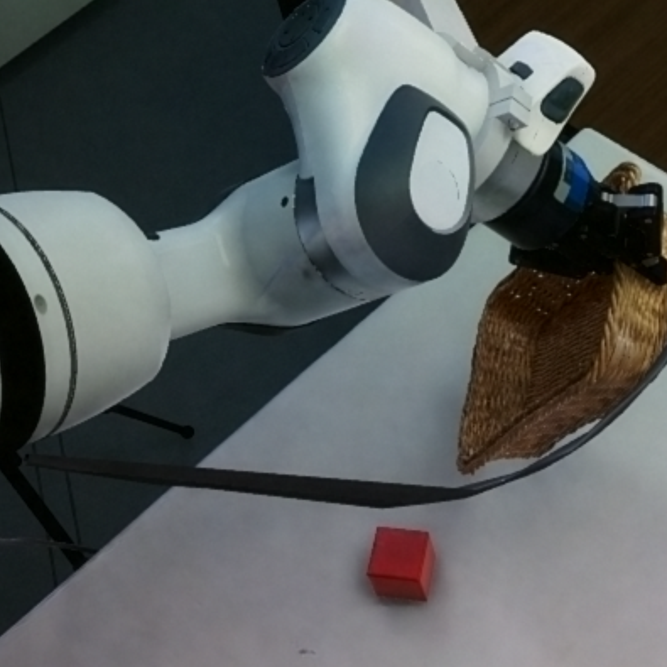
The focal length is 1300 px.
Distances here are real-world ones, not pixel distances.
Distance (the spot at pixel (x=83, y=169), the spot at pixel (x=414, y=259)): 80.7 in
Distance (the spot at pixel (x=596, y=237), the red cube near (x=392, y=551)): 16.2 in
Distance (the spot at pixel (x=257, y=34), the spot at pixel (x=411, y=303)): 61.1 in
